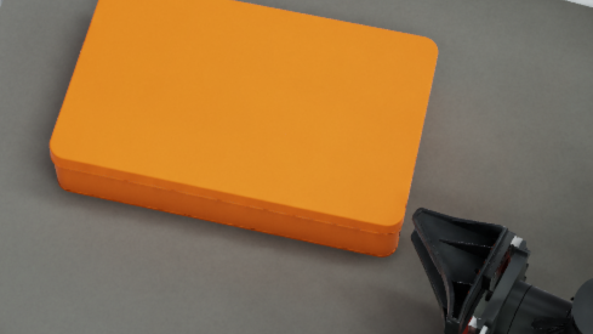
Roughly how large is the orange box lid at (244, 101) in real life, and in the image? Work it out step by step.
Actual size ≈ 32.1 cm
Opposite edges: (75, 66), (420, 138)
Apparent size = √((420 − 75)² + (138 − 66)²) = 352 px
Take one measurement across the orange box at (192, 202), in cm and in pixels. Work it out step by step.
Actual size ≈ 31.3 cm
Opposite edges: (57, 176), (397, 242)
Apparent size = √((397 − 57)² + (242 − 176)²) = 346 px
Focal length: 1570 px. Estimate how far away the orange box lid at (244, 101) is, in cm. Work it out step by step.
Distance = focal length × actual size / apparent size = 1570 × 32.1 / 352 = 143.2 cm
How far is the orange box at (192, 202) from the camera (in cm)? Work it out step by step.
Distance = focal length × actual size / apparent size = 1570 × 31.3 / 346 = 142.0 cm
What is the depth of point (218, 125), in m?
1.409
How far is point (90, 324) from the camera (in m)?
1.386
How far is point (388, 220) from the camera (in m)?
1.357
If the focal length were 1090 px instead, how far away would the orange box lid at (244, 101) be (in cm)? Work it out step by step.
Distance = focal length × actual size / apparent size = 1090 × 32.1 / 352 = 99.4 cm
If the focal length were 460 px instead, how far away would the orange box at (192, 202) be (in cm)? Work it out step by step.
Distance = focal length × actual size / apparent size = 460 × 31.3 / 346 = 41.6 cm
